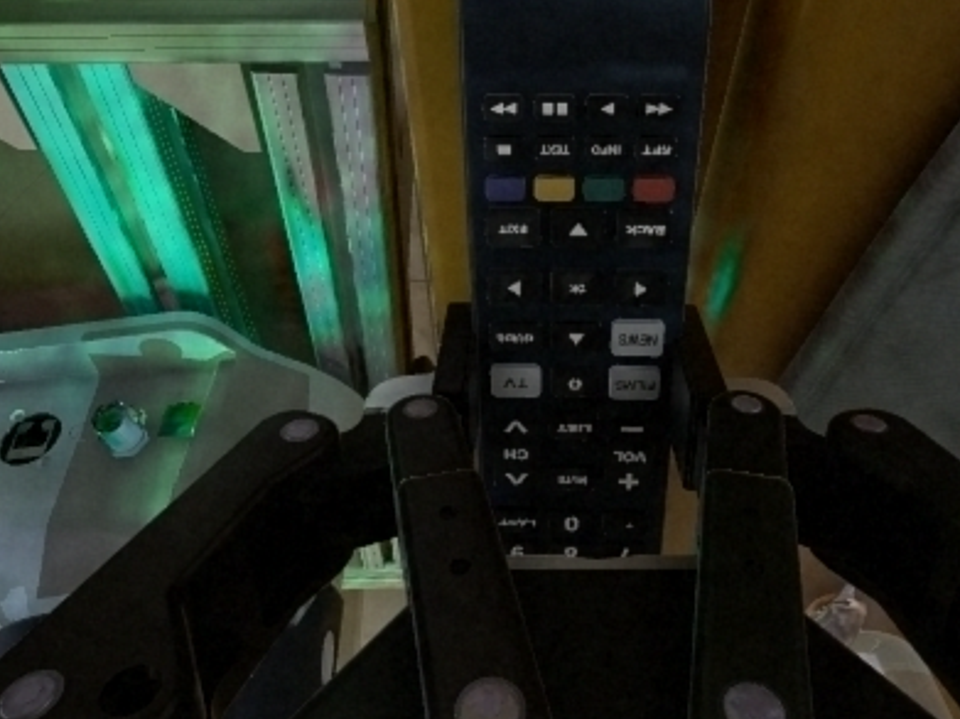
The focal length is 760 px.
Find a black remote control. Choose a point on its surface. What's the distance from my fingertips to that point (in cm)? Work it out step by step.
Where the fingertips would meet: at (570, 340), depth ≈ 17.2 cm
Black remote control: at (556, 217), depth ≈ 13.9 cm
Ahead = object depth - fingertip depth = 13.9 - 17.2 = -3.3 cm
Right of the fingertips ≈ -0.4 cm
Down from the fingertips ≈ -2.5 cm
Total distance = sqrt(ahead^2 + right^2 + down^2) = sqrt((-3.3)^2 + (-0.4)^2 + (-2.5)^2) = 4.2 cm
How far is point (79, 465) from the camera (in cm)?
29.3
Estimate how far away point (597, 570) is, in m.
0.098
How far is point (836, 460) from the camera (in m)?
0.123
